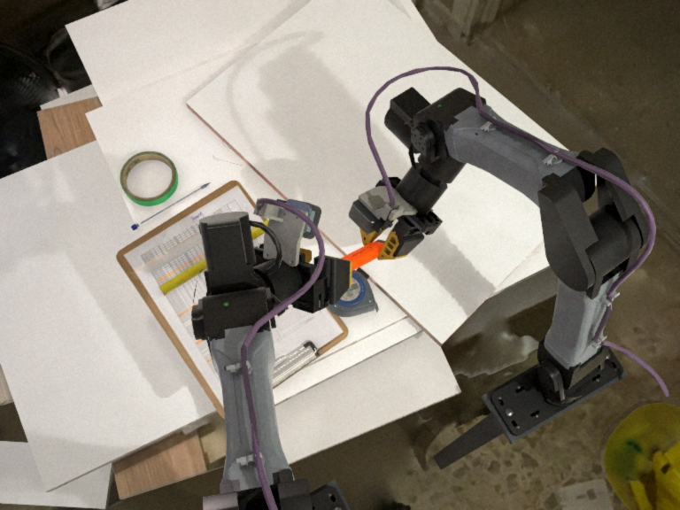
The yellow tube @ <199, 266> and the ballpoint pen @ <145, 220> sit about 11.8 cm from each other.
distance from the green tape roll @ <174, 182> to the orange highlighter @ <356, 255> is roughly 34.8 cm
The orange highlighter @ <356, 255> appears at a camera distance of 107.7 cm.
From the viewpoint of this photo, the ballpoint pen @ <145, 220> is 122.3 cm away.
Measured from the camera, the yellow tube @ <199, 266> is 119.9 cm away.
